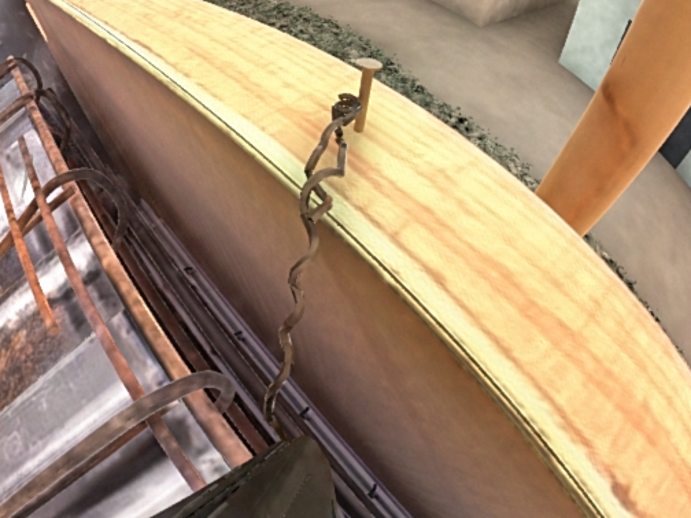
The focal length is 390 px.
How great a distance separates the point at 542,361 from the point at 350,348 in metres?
0.073

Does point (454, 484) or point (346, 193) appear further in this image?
point (454, 484)

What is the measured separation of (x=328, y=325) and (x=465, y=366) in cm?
7.3

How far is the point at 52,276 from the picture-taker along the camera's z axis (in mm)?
218

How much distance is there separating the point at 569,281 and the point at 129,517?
17.2 centimetres

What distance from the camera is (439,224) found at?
82mm

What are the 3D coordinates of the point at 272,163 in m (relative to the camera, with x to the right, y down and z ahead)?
(-0.017, -0.023, 0.089)

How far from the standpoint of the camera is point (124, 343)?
15.3 centimetres

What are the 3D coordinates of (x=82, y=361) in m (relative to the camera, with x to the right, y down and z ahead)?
(-0.122, 0.046, 0.147)

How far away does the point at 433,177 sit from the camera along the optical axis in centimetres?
8.8

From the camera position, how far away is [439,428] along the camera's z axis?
0.100m

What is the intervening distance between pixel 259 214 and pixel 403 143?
0.164ft

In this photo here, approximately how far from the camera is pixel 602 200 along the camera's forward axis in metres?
0.272

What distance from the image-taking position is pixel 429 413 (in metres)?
0.099

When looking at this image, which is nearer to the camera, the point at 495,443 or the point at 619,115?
the point at 495,443

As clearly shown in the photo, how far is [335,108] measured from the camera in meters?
0.089

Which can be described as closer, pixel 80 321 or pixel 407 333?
pixel 407 333
